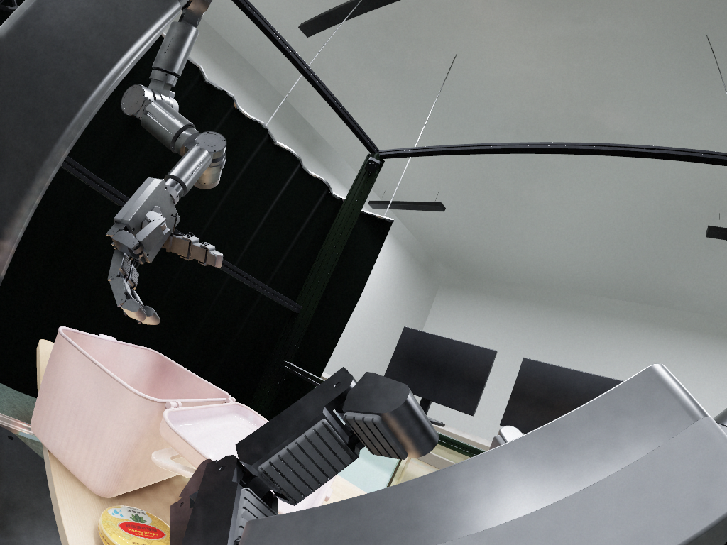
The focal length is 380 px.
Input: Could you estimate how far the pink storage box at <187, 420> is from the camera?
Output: About 1.1 feet
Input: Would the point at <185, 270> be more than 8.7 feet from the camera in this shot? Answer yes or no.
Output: No
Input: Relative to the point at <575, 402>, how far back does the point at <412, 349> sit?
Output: About 2.1 feet
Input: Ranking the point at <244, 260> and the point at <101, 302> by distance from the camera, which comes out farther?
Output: The point at <244, 260>
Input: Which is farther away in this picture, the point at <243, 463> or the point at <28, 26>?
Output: The point at <28, 26>
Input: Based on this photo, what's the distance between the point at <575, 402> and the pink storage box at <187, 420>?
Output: About 5.6 feet
